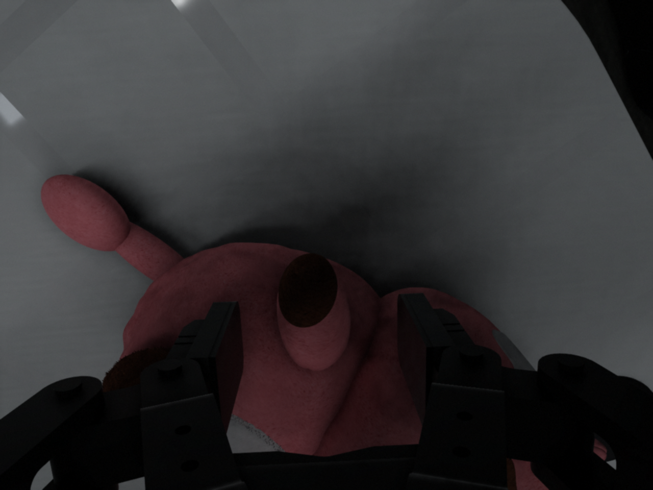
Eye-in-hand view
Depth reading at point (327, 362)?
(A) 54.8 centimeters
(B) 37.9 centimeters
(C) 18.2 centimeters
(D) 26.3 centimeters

(C)

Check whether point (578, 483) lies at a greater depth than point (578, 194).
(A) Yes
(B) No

(B)

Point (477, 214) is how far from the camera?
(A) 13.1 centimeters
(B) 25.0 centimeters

(B)

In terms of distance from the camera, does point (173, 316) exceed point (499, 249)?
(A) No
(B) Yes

(A)

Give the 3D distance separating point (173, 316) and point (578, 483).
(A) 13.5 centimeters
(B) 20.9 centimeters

(A)

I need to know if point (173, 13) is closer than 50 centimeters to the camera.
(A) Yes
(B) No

(A)

